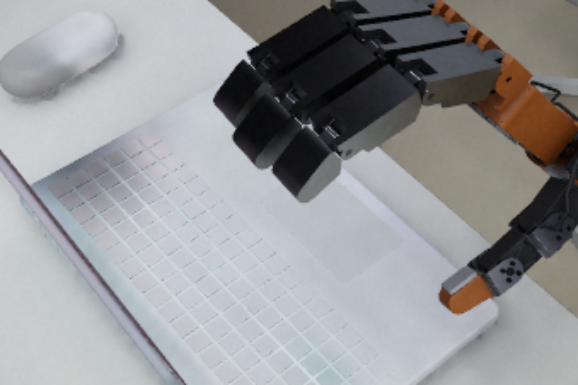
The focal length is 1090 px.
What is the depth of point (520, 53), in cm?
214.4
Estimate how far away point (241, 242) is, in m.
0.939
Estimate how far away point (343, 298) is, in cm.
90.6
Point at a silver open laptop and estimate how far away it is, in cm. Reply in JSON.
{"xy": [270, 341], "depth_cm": 87.3}
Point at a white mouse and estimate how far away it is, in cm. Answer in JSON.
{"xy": [14, 70], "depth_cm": 105.5}
